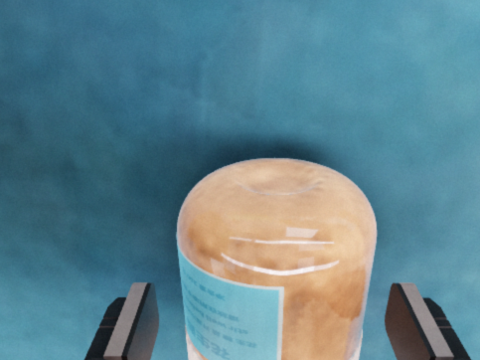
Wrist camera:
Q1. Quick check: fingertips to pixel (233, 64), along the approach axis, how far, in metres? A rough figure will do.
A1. Pixel (233, 64) is 0.04m ahead.

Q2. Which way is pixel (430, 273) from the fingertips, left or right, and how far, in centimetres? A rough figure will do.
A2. I'd say 8cm to the right.

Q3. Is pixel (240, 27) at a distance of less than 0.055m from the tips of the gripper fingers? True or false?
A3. False.

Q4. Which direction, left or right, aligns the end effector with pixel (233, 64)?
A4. I'm going with left.

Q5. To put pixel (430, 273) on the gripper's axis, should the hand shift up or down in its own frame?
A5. It's down in the gripper's frame.

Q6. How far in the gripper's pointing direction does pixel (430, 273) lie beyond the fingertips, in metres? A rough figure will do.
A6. Around 0.04m to go.

